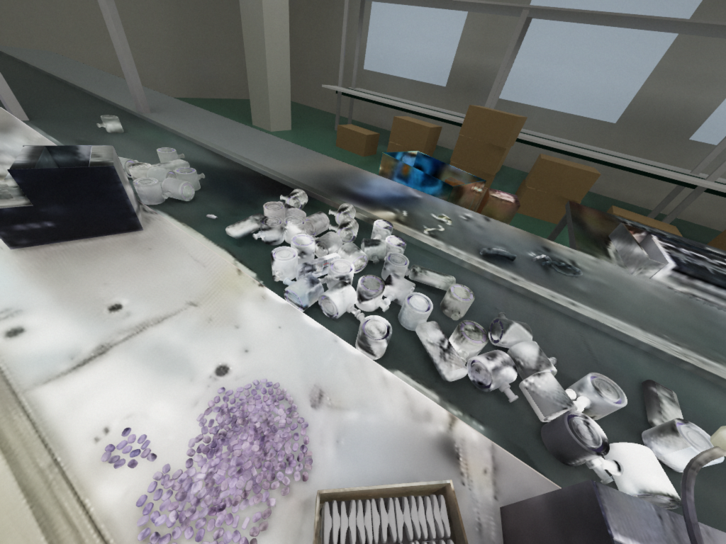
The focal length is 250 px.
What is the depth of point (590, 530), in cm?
17.8
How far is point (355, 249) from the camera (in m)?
0.554
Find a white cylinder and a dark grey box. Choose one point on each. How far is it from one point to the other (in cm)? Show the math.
White cylinder: at (394, 263), depth ≈ 54.0 cm
Dark grey box: at (90, 175), depth ≈ 44.2 cm
Difference in the image plane ≈ 57.7 cm
Depth difference = 54.0 - 44.2 = 9.8 cm
Total distance = sqrt(difference in the image plane^2 + depth difference^2) = sqrt(57.7^2 + 9.8^2) = 58.5 cm
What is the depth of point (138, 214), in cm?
54.1
